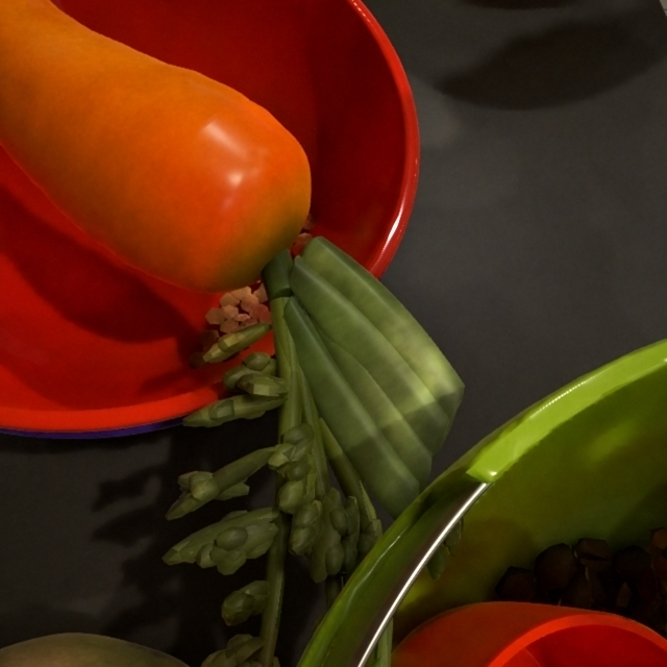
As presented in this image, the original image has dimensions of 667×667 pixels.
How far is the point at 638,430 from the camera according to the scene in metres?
0.125

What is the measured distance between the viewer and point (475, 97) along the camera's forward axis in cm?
21.8

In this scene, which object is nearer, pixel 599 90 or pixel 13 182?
pixel 13 182

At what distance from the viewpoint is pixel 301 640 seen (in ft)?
0.485

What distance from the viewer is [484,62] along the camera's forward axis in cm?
22.5

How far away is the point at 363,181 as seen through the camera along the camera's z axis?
0.161m

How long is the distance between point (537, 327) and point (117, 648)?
141 mm

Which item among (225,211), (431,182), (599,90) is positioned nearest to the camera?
(225,211)

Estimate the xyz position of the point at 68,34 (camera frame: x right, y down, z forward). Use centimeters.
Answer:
(-5.0, -5.7, 11.6)

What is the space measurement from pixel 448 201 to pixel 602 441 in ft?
0.330

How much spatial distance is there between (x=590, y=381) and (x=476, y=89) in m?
0.169

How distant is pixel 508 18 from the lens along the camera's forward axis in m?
0.235

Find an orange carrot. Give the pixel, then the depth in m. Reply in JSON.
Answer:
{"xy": [109, 162], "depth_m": 0.103}

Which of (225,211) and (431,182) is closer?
(225,211)

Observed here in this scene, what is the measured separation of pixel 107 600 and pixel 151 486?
0.028 meters

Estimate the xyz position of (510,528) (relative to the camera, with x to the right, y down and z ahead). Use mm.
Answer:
(39, 43, 136)

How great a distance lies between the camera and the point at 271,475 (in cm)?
16.1

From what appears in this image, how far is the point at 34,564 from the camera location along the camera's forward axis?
0.146 metres
